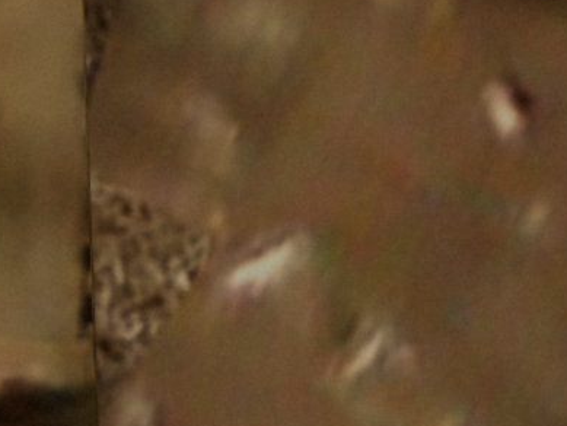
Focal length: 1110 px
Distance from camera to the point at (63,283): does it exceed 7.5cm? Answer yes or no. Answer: yes
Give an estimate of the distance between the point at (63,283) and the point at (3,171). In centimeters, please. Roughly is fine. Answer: 2cm
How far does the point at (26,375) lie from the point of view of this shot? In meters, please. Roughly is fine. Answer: 0.16m
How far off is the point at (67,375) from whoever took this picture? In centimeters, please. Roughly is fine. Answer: 16cm
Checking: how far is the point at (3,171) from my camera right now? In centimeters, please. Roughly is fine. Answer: 16cm
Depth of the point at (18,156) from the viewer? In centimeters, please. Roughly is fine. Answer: 16cm
